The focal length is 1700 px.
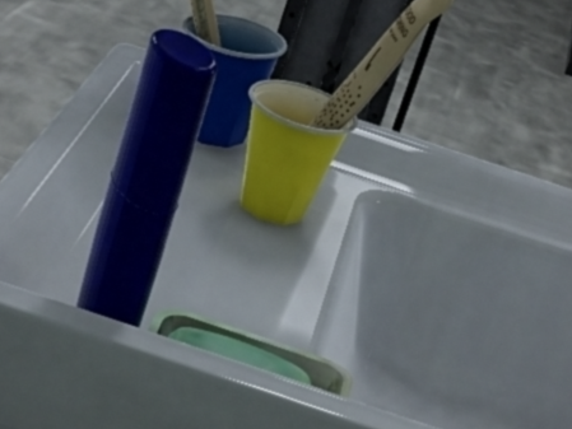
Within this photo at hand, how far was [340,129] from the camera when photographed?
1142 millimetres

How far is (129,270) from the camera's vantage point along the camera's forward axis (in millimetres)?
877

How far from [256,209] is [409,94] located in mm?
819

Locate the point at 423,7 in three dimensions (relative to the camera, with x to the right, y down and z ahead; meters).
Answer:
(0.088, -0.133, 1.085)

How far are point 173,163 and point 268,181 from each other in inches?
10.73

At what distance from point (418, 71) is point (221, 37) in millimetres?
706

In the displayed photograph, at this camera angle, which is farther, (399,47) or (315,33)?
(315,33)

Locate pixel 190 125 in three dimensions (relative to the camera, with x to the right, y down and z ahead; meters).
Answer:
(-0.047, -0.044, 0.844)

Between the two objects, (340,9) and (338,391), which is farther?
(340,9)

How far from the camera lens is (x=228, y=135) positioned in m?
1.21

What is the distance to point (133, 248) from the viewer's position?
2.861 ft

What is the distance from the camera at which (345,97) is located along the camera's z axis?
1109 mm

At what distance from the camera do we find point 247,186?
1.14m

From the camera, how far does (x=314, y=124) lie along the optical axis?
112.8 cm

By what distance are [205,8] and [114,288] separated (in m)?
0.36

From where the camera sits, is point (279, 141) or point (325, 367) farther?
point (279, 141)

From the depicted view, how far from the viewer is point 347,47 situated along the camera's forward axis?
1.87m

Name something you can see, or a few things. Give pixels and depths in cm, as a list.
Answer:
- toothbrush sachet (380,59): 110.0 cm
- dark blue container (133,241): 87.1 cm
- yellow cup (279,111): 115.6 cm
